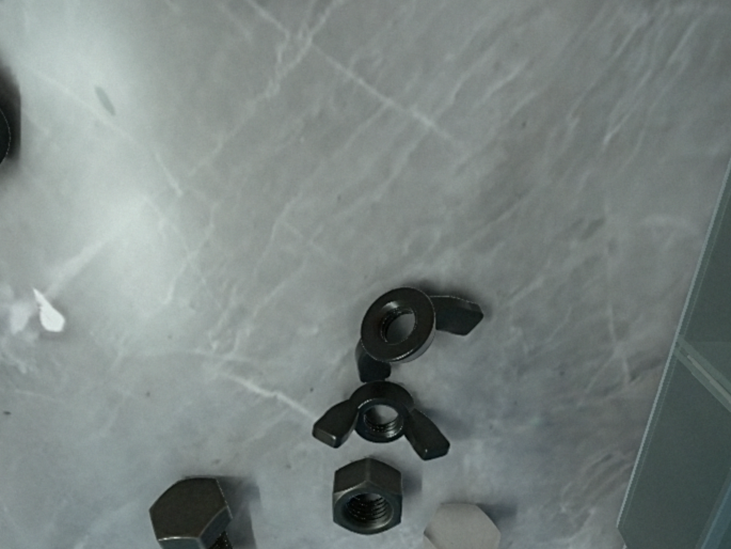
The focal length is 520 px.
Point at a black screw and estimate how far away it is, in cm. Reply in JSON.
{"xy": [201, 536], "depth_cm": 16.5}
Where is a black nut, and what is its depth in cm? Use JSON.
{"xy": [347, 510], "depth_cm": 17.6}
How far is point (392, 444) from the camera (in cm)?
17.5
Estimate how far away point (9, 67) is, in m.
0.120
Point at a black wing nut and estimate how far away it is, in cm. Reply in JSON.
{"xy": [365, 395], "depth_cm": 15.9}
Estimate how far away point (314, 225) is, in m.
0.138
